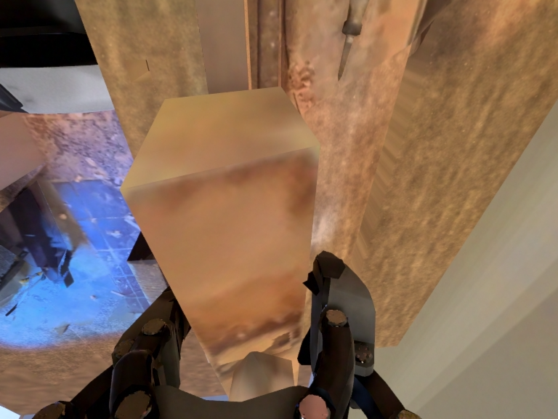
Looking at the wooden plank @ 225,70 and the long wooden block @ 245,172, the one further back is the wooden plank.
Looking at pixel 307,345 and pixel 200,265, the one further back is pixel 307,345.
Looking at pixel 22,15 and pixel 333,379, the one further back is pixel 22,15.
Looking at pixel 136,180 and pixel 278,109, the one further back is pixel 278,109.
